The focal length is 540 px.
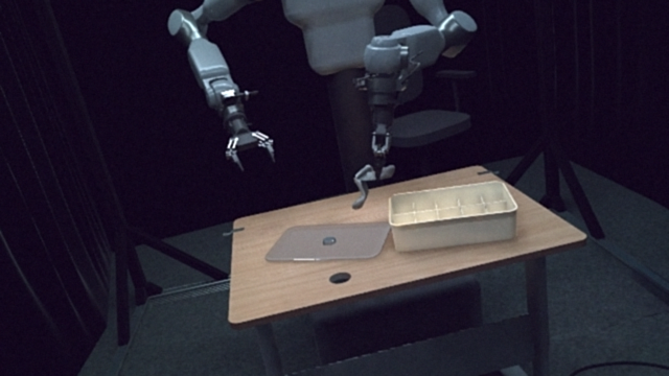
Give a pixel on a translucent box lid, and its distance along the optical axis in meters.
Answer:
[324, 235], 1.423 meters

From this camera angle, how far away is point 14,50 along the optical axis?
2.411 meters

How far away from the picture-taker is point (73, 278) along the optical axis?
230.9 centimetres

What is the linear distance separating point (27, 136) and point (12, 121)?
24.5 centimetres

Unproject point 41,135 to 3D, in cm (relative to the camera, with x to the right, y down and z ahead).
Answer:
(-136.8, -24.6, 251.9)

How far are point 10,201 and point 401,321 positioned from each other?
1.490 meters

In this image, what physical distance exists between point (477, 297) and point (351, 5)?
0.994 m

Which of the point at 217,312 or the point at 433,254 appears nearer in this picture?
the point at 433,254

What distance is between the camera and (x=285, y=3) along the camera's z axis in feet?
5.233

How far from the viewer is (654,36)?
2.415 meters

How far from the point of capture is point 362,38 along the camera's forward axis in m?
1.649

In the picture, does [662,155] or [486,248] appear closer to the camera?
[486,248]

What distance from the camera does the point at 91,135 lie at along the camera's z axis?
2.316 meters

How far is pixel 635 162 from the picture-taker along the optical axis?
2723 millimetres

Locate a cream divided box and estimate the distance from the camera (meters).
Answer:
(423, 209), 1.401 meters

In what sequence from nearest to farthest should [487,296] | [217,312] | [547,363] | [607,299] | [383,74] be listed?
1. [383,74]
2. [547,363]
3. [607,299]
4. [487,296]
5. [217,312]

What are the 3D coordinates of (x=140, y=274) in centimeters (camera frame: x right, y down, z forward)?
(-91.3, 40.6, 254.3)

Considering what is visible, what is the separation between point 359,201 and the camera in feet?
4.319

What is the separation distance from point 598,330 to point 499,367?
611 millimetres
